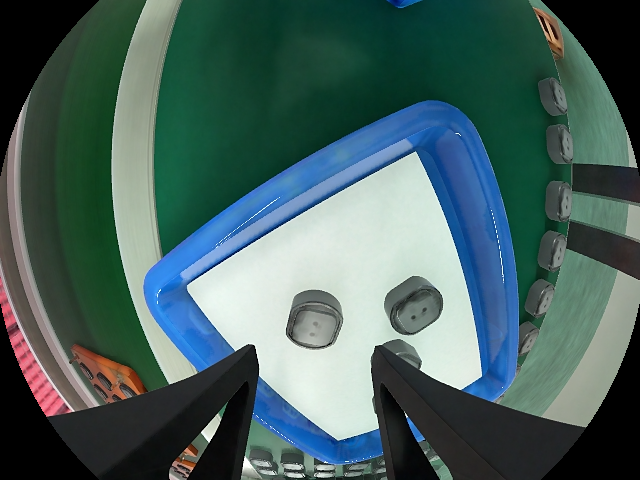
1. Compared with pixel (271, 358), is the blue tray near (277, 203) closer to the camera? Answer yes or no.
Yes
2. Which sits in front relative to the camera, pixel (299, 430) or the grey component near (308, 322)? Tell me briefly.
The grey component near (308, 322) is in front.
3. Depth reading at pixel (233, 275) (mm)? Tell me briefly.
I'd estimate 104 millimeters.
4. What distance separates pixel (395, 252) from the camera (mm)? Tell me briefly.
Approximately 101 millimeters.
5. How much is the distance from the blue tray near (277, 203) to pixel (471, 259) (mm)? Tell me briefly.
Just about 104 millimeters.
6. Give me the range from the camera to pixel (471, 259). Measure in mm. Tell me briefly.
Its depth is about 103 millimeters.
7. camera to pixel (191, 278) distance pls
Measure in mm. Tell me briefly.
It's 105 millimeters away.
